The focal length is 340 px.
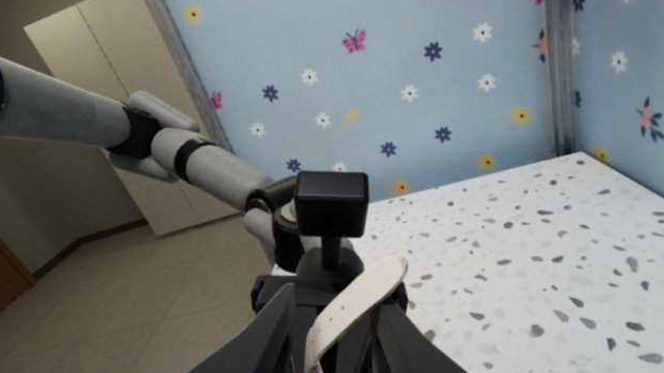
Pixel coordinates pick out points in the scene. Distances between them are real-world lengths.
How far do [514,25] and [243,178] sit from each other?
64.3 centimetres

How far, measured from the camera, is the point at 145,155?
48.0 cm

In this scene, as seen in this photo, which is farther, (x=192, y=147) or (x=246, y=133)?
(x=246, y=133)

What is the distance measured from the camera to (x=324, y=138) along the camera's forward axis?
2.717ft

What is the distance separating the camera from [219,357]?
6.6cm

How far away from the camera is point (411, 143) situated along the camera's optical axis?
2.657ft

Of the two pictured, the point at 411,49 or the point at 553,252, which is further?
the point at 411,49

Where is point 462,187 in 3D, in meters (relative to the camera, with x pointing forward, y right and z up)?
(0.749, 0.289, -0.002)

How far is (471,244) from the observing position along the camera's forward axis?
22.70 inches

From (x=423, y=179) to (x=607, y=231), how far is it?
396 mm

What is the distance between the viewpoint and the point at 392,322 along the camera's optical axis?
8.3cm

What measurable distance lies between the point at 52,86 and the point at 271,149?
51.4 centimetres

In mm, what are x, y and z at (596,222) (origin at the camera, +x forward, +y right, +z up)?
(528, 414, -56)

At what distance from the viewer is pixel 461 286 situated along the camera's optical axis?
50.2 centimetres

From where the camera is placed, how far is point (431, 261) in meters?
0.571

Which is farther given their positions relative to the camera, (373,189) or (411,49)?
(373,189)

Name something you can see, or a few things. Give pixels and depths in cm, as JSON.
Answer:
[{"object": "pink wristwatch", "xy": [379, 277], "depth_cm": 10.0}]

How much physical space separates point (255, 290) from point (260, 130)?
2.177 feet
